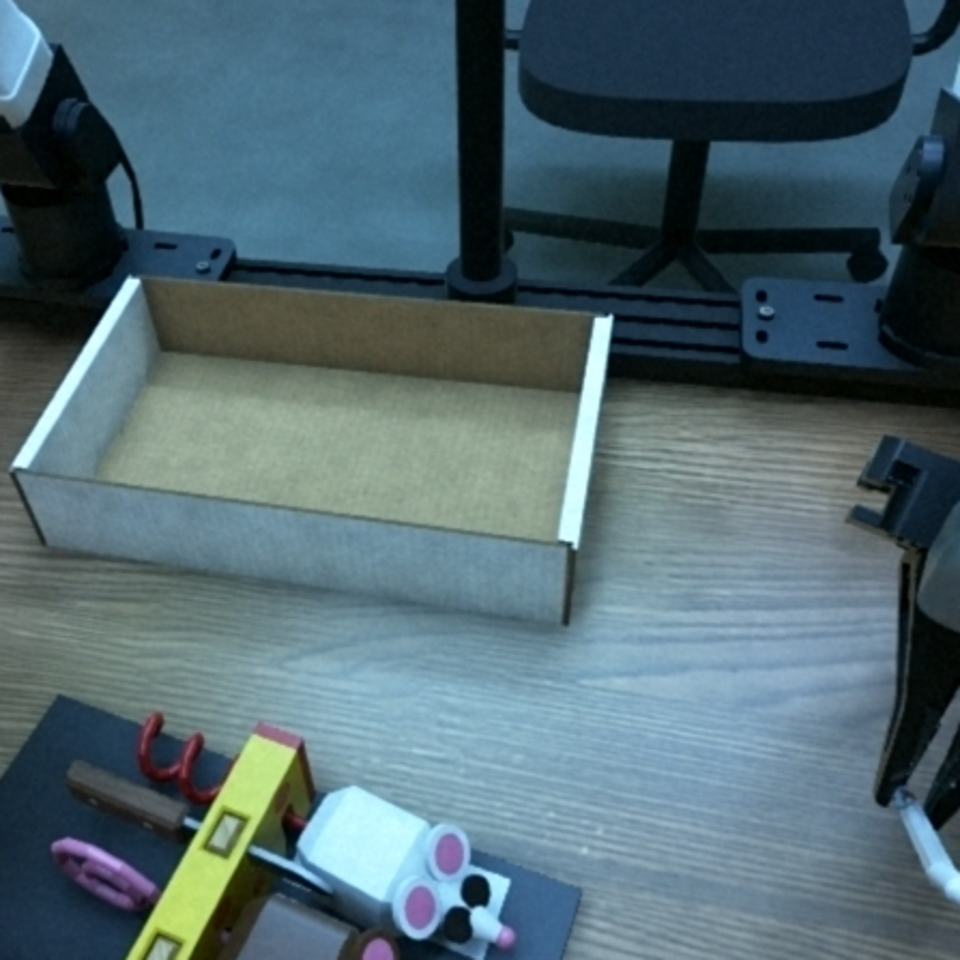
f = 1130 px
How long is the box at (235,460) please? Use inches. Answer: 11.0 inches.
What distance is the cheese at (248,791) from the camera at? Use inches. Answer: 17.0 inches.
Estimate the distance that separates the knife at (102,782) and the cane at (954,881). Use inches. Answer: 11.8 inches.
Which is nearest the camera out of the box at (235,460) and the white mouse at (346,838)? Answer: The white mouse.
